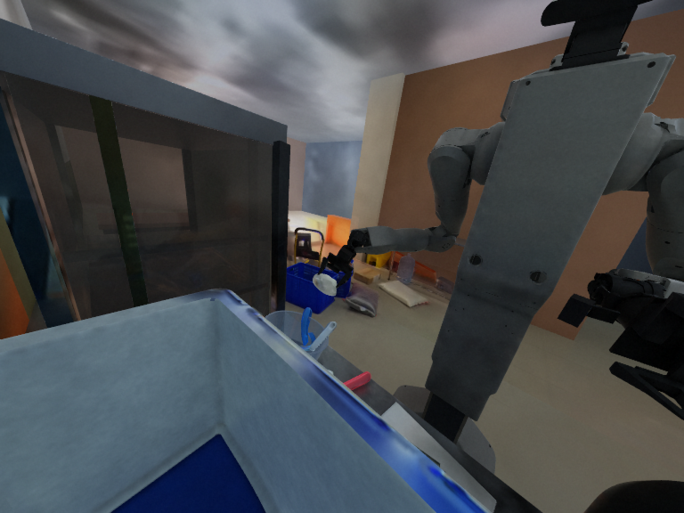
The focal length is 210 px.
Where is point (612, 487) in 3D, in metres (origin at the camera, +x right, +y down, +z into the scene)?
(0.234, 0.200, 0.178)

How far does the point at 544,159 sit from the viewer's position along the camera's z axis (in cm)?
41.0

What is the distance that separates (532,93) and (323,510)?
758 mm

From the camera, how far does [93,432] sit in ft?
0.965

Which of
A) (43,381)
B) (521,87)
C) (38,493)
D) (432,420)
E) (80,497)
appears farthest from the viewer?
(432,420)

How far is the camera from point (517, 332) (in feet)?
1.745

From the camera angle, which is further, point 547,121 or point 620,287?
point 547,121

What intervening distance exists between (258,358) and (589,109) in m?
0.697

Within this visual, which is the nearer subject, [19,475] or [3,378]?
[3,378]

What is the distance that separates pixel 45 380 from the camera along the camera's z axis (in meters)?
0.247

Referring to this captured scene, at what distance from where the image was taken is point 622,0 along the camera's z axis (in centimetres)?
32.4

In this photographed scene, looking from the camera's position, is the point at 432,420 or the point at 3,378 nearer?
the point at 3,378

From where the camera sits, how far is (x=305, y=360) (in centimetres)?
26.6

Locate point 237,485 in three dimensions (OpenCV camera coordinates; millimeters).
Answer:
(-191, 418, 376)

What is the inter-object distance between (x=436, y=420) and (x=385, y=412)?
31.9 cm

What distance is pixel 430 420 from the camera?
2.459 ft

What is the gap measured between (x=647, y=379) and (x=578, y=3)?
59.6 centimetres

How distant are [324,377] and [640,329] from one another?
1.411ft

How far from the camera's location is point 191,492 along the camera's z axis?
363 mm

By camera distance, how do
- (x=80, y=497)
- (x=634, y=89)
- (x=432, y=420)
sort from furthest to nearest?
(x=432, y=420), (x=634, y=89), (x=80, y=497)

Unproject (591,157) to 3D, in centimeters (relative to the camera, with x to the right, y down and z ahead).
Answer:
(45.1, -17.9, 37.2)

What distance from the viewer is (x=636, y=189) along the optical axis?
0.435 meters

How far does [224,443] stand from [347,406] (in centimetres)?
41.1
